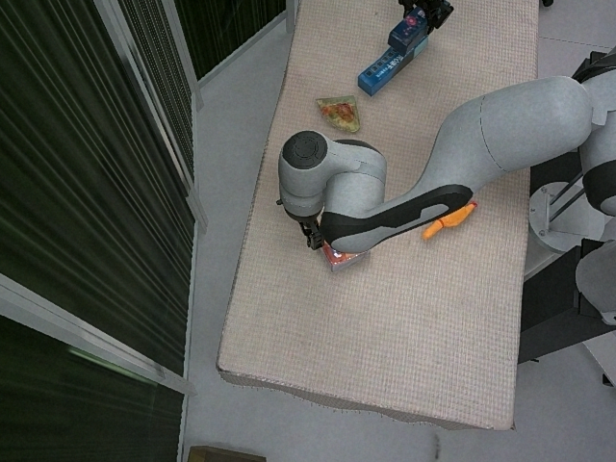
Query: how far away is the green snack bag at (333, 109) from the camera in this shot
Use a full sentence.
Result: The green snack bag at (333, 109) sits 1.35m from the camera.
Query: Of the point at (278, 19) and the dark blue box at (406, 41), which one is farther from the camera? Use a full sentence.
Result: Between the dark blue box at (406, 41) and the point at (278, 19), the one lying at greater depth is the point at (278, 19).
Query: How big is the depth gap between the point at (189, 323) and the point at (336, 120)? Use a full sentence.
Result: From the viewpoint, the point at (189, 323) is farther than the point at (336, 120) by approximately 0.44m.
